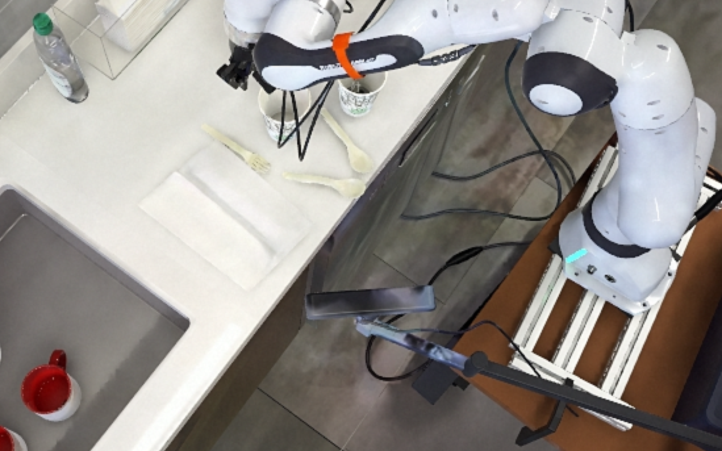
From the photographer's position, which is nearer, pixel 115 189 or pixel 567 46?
pixel 567 46

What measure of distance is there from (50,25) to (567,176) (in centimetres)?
160.4

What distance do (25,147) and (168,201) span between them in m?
0.270

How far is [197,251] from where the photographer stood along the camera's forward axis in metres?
1.629

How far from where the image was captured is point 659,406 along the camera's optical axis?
1.743 meters

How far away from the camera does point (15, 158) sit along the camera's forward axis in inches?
65.13

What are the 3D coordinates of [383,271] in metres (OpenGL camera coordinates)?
(0.059, -0.122, -2.551)

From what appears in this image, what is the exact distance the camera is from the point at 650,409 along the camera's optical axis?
1.740 m

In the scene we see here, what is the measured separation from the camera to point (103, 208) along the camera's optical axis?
1640 mm

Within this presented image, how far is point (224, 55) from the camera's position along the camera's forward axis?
175.5 cm

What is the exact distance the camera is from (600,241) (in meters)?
1.658

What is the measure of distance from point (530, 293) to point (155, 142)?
2.416 feet

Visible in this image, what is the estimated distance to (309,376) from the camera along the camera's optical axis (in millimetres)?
2442

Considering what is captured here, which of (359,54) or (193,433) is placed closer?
(359,54)

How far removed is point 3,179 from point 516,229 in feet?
4.698

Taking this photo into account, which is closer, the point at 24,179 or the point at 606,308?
the point at 24,179

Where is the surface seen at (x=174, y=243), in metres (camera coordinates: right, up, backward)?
(-0.318, -0.031, -1.631)

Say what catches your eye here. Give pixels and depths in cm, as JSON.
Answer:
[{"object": "fork", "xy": [251, 159], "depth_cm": 169.2}, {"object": "folded white sheet", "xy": [225, 229], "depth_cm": 164.2}]
